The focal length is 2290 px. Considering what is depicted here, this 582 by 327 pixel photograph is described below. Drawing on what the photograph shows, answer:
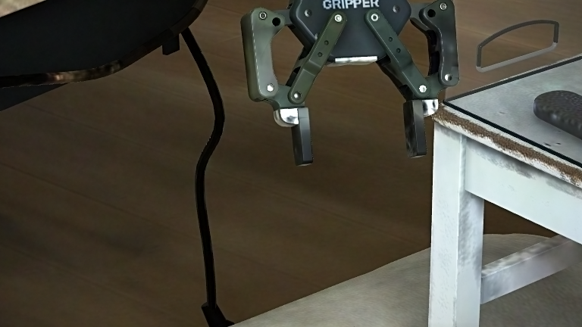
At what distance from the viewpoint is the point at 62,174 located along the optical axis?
10.981 feet

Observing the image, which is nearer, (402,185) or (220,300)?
(220,300)

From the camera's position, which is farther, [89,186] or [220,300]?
[89,186]

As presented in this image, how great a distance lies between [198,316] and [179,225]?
306 millimetres

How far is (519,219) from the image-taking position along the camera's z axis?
3.142 m

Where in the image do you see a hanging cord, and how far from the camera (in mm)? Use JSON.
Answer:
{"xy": [218, 119], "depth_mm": 2041}

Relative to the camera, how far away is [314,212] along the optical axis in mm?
3185

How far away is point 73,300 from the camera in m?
2.923

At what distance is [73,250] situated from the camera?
10.089ft

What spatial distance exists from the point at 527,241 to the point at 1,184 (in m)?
1.397

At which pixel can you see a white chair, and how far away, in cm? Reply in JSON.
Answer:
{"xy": [536, 172], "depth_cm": 159.4}

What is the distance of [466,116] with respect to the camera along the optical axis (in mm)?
1633

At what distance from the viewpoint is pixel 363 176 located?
3310 millimetres

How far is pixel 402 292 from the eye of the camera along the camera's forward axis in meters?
1.904

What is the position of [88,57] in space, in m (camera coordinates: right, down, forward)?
(-0.165, -0.086, 1.858)

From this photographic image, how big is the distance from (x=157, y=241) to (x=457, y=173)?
1.480m

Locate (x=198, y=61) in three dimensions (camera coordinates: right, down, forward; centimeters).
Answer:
(-8.3, -9.1, 205.1)

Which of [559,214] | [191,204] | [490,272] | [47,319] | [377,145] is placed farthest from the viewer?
[377,145]

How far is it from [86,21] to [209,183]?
145.9 cm
